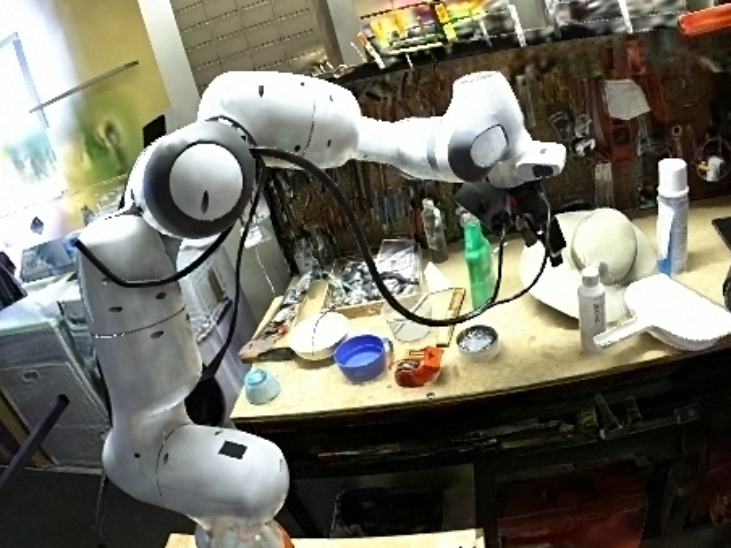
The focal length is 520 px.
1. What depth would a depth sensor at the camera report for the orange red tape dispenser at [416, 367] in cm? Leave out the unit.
97.6
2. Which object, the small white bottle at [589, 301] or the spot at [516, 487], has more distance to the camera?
spot at [516, 487]
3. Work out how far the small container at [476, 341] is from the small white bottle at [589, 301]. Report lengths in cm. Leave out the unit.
25.7
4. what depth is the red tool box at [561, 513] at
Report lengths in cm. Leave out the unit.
110.6
